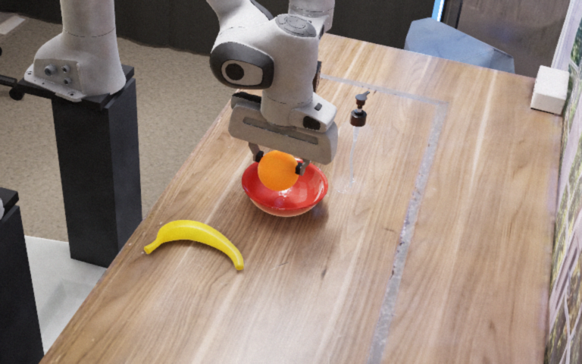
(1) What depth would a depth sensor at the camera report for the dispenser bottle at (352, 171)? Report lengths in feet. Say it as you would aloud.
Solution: five feet
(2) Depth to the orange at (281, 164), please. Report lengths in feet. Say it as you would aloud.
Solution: five feet
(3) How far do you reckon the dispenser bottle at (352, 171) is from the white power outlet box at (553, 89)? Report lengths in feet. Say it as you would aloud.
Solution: two feet
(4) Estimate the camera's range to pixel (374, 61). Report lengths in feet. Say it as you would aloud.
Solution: seven feet
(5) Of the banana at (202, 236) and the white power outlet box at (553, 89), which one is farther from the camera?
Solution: the white power outlet box
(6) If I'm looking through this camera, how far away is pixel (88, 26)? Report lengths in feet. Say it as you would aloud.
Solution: six feet
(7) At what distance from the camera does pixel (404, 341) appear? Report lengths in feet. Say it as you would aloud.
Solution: four feet
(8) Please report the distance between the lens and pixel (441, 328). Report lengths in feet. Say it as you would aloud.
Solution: four feet
